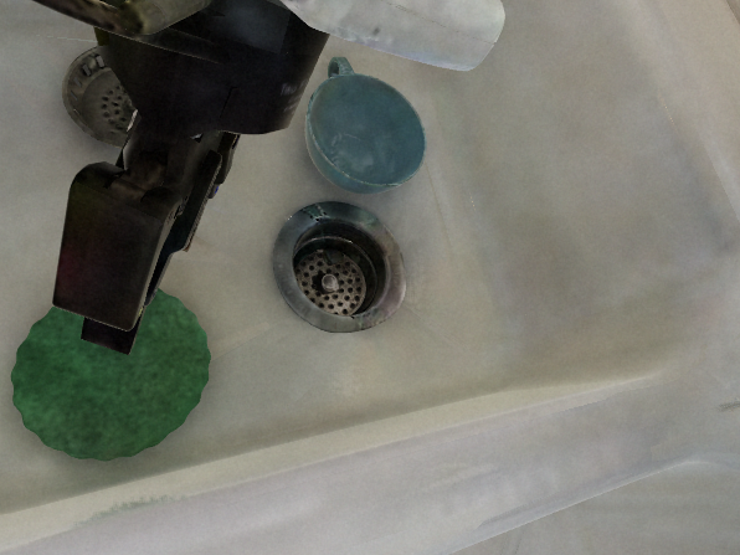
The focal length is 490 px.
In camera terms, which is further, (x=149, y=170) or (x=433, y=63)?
(x=149, y=170)

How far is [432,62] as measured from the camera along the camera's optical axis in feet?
0.43

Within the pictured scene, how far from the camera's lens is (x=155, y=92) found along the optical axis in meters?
0.16

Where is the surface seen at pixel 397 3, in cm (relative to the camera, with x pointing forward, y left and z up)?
(10.7, -0.6, 6.0)

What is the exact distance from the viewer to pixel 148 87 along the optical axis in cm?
16.0

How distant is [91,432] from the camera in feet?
0.83

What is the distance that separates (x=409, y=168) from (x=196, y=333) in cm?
22.0

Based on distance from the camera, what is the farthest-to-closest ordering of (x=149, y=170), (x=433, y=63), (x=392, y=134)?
1. (x=392, y=134)
2. (x=149, y=170)
3. (x=433, y=63)

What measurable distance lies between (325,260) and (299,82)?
0.895 ft

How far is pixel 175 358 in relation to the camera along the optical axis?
0.28m

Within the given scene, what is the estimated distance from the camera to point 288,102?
18.1cm

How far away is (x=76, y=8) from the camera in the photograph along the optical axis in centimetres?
10.2

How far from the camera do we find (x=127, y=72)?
160mm

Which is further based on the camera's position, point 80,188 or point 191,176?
point 191,176

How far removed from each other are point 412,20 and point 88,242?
0.387 ft

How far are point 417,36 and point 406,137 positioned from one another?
0.32 m

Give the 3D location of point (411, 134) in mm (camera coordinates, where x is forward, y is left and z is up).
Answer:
(421, -36, 123)
